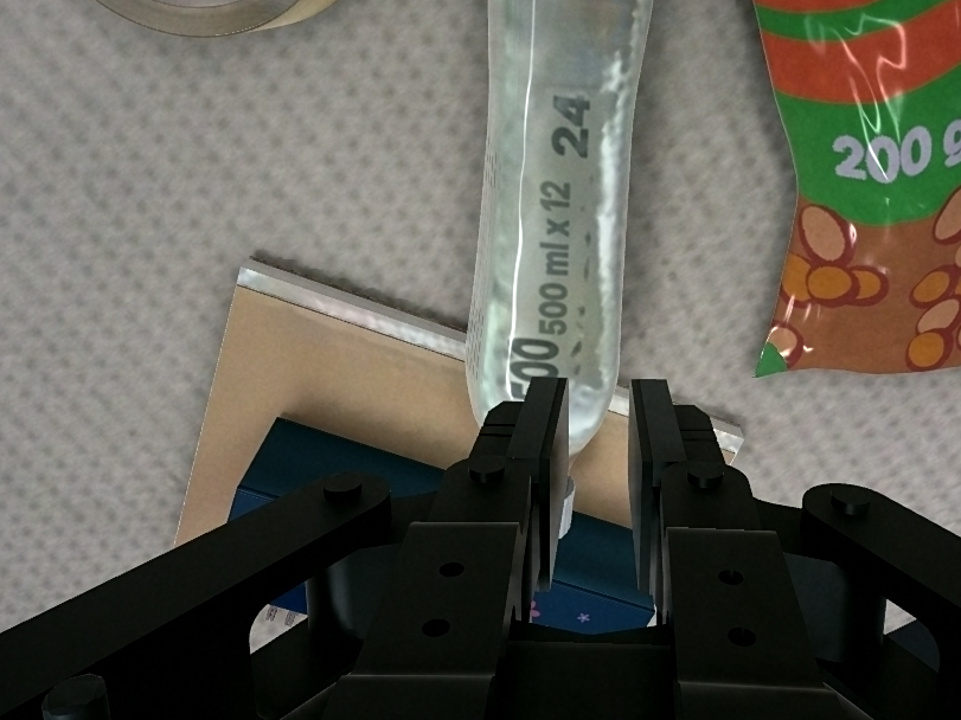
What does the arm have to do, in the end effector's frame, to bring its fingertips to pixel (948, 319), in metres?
It's 0.132 m to the right, 0.026 m down and 0.167 m forward in the gripper's frame.
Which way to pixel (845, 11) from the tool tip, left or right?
Right!
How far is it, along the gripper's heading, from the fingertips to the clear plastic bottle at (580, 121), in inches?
That'd be 4.5 in.
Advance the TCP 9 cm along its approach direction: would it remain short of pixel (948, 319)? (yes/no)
Yes
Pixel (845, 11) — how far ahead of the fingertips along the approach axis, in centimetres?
I'd say 13.9 cm.
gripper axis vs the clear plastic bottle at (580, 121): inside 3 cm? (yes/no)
No
